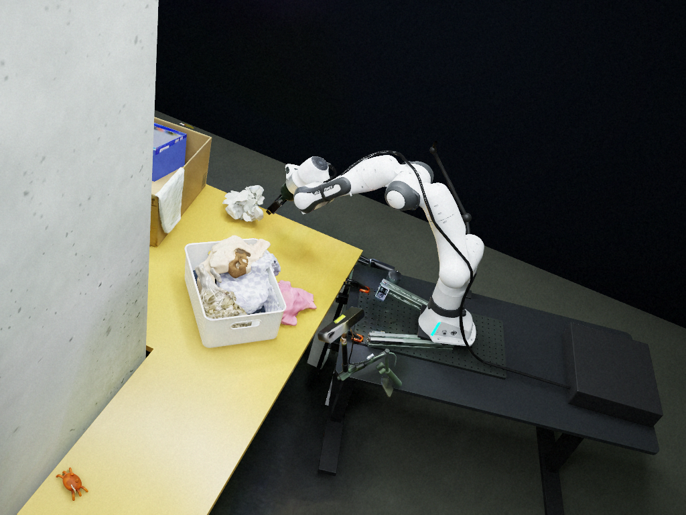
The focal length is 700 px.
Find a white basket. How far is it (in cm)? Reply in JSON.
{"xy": [210, 329], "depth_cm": 237.7}
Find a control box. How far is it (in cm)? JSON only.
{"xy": [596, 371], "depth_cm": 265.6}
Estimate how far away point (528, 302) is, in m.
4.120
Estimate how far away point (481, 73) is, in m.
3.788
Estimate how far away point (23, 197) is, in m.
1.390
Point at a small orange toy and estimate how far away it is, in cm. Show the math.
Location: (69, 479)
Endpoints: (63, 470), (80, 496)
Size in pixels = sqrt((80 - 63)^2 + (496 - 470)^2) = 31 px
Physical size: about 9.3 cm
Depth = focal length * physical size / size in pixels = 700 * 9.3 / 31 = 210.0 cm
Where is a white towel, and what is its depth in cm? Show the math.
Location: (244, 206)
Endpoints: (242, 190), (246, 221)
Size in pixels = sqrt((246 - 242)^2 + (221 - 190)^2) = 31 px
Physical size: about 13.5 cm
Depth = focal length * physical size / size in pixels = 700 * 13.5 / 31 = 304.8 cm
